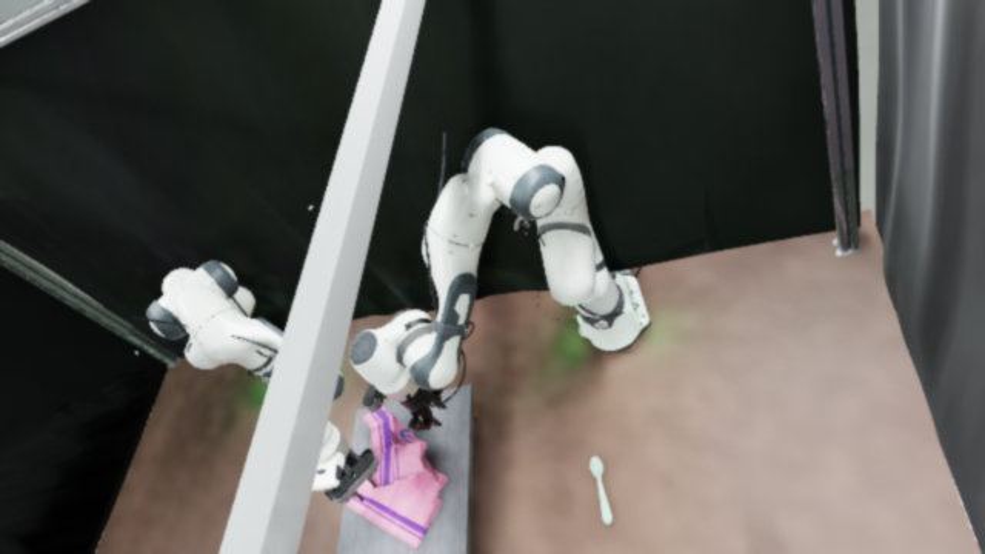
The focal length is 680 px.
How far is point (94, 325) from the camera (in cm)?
234.8
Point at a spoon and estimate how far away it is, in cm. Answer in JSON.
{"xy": [597, 468], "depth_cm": 160.0}
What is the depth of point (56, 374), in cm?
219.8
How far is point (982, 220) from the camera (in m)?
0.83
